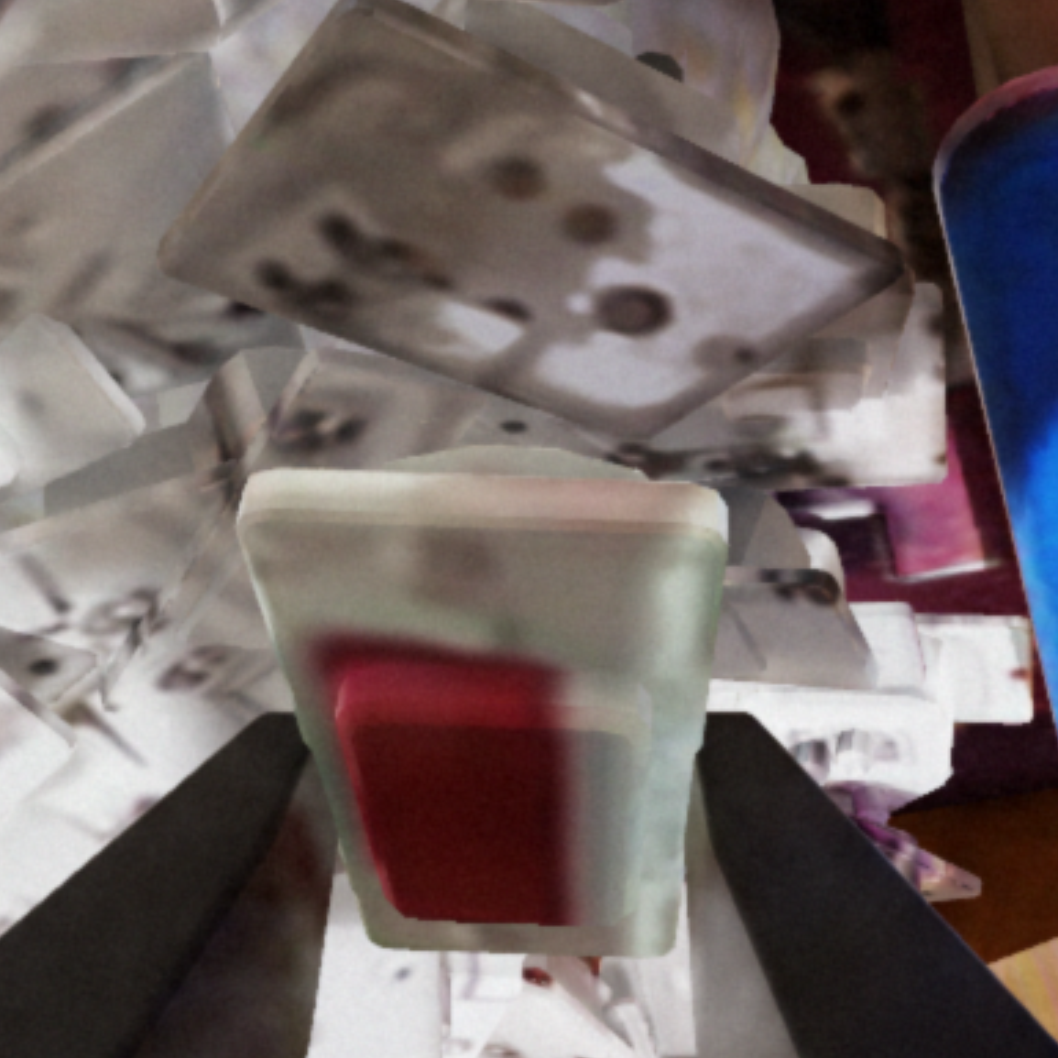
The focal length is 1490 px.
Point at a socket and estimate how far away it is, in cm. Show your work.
Location: (539, 196)
Edges: (258, 107), (840, 317)
Apparent size = √((840 − 258)² + (317 − 107)²) = 619 px
Real size ≈ 5.7 cm
Distance = focal length × real size ÷ apparent size = 1490 × 5.7 ÷ 619 = 13.7 cm
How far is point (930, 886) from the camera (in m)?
0.273
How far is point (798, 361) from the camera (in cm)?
15.3
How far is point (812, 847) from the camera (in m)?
0.075
